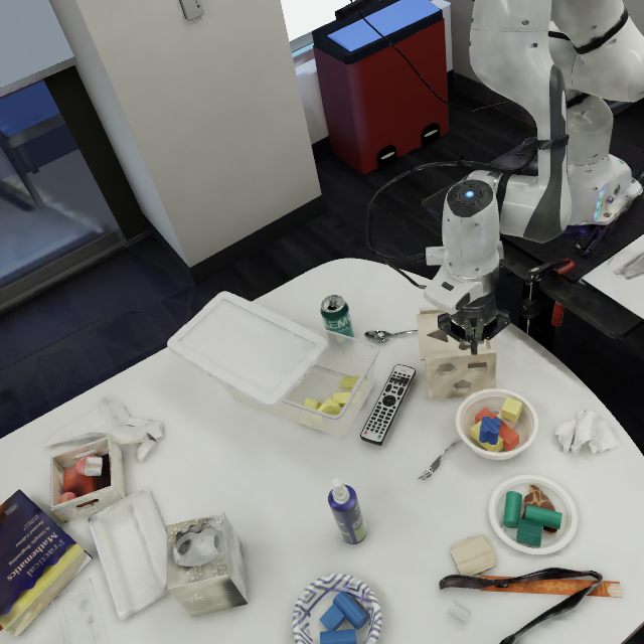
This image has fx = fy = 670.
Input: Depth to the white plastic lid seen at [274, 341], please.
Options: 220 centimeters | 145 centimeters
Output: 145 centimeters
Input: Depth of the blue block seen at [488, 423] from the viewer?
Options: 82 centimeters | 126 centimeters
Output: 126 centimeters
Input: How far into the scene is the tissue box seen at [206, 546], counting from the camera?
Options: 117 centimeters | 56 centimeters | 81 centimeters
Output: 117 centimeters
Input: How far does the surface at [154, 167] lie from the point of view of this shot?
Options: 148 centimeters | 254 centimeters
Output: 254 centimeters
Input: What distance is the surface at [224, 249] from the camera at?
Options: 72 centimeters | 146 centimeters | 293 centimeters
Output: 293 centimeters
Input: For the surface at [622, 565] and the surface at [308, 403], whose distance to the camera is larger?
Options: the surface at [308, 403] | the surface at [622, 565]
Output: the surface at [308, 403]
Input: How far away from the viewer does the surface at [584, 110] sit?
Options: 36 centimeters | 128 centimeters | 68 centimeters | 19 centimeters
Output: 128 centimeters
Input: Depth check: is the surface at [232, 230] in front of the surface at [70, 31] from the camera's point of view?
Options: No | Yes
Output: No
